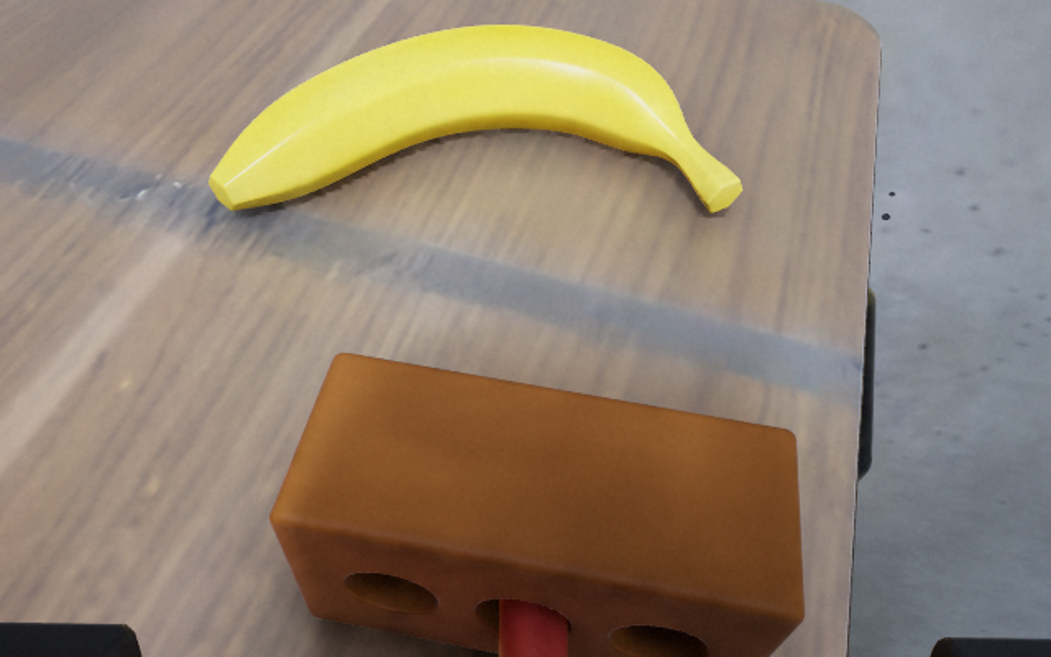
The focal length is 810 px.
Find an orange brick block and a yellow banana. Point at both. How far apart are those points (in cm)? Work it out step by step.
Orange brick block: pixel (660, 501), depth ≈ 15.5 cm
Yellow banana: pixel (618, 97), depth ≈ 28.1 cm
Offset in the image plane ≈ 11.3 cm
Depth offset = 28.1 − 15.5 = 12.6 cm
Straight-line distance = √(offset in the image plane² + depth offset²) = √(11.3² + 12.6²) = 16.9 cm
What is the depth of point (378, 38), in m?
0.341
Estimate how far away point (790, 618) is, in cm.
14.3
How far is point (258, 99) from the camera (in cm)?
31.1
